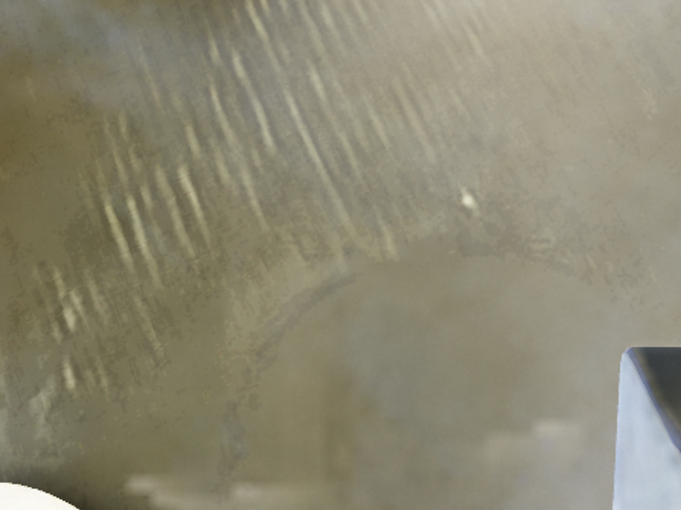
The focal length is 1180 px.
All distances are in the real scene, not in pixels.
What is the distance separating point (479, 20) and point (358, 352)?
0.076m

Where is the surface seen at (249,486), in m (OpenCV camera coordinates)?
(-0.017, 0.044, 0.225)

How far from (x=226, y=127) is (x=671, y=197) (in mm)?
93

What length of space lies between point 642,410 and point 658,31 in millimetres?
171

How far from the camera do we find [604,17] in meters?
0.244

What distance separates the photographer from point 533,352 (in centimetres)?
22.5

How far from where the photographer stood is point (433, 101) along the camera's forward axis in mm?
243

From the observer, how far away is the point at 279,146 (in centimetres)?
24.5

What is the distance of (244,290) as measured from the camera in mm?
237

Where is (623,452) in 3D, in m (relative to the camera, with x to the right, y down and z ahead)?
(0.023, 0.016, 0.094)

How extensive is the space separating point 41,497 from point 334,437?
54 millimetres

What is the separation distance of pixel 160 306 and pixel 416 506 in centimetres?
6.5

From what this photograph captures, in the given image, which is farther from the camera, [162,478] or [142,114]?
[142,114]

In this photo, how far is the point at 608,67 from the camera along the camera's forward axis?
0.788 feet

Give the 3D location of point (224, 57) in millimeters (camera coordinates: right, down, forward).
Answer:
(-25, -43, 253)

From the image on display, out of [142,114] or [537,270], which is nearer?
[537,270]

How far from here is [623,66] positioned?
24.0 cm

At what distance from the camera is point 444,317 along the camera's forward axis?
0.229 meters

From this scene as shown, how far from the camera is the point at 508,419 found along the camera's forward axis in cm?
22.2

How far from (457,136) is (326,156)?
27 mm
